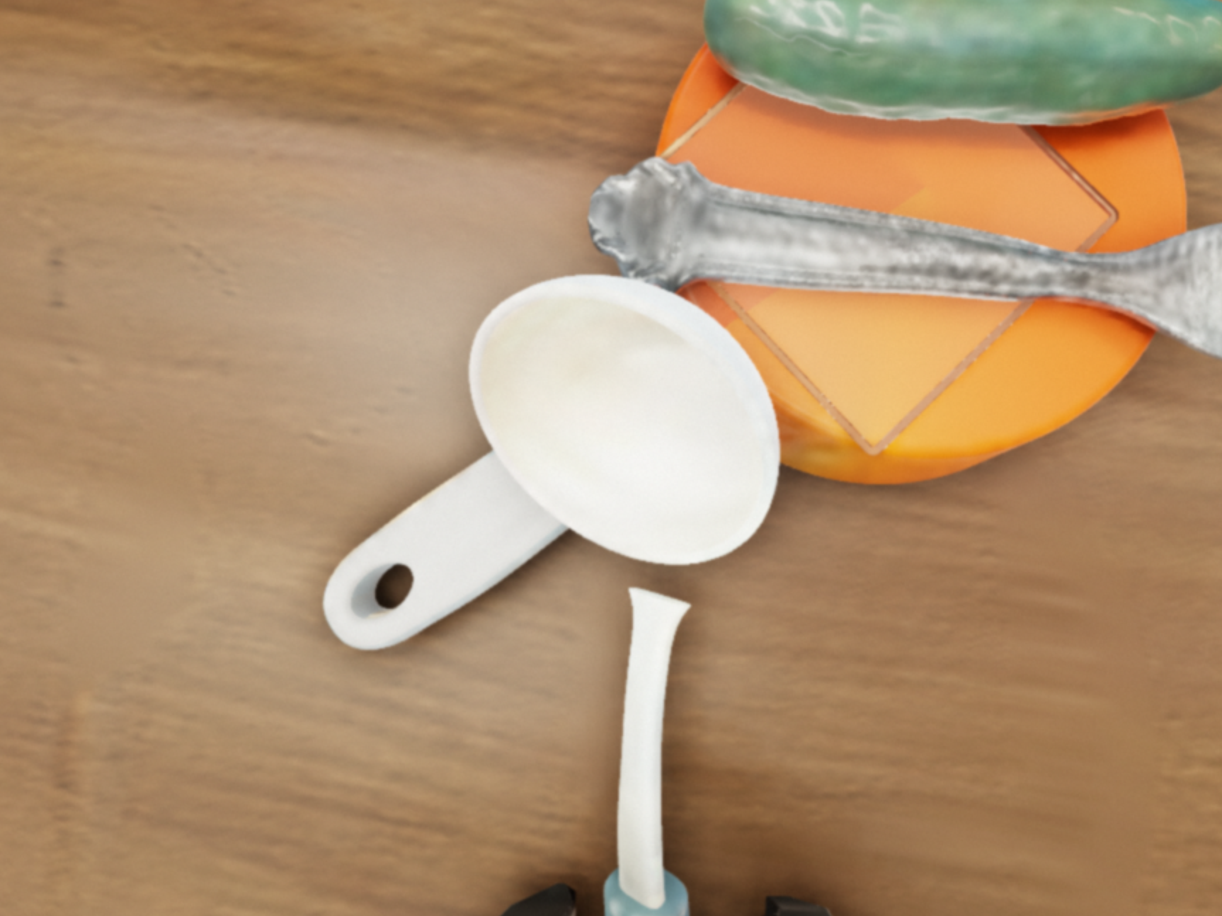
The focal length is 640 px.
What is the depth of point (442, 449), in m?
0.126
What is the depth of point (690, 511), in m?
0.105
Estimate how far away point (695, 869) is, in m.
0.118
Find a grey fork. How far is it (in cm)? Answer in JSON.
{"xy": [703, 231], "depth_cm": 9.4}
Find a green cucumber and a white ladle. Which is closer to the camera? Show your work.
Green cucumber: at (814, 21), depth ≈ 8.5 cm
White ladle: at (661, 458), depth ≈ 11.0 cm
Comparison: 8.5 < 11.0
Closer to the camera: green cucumber
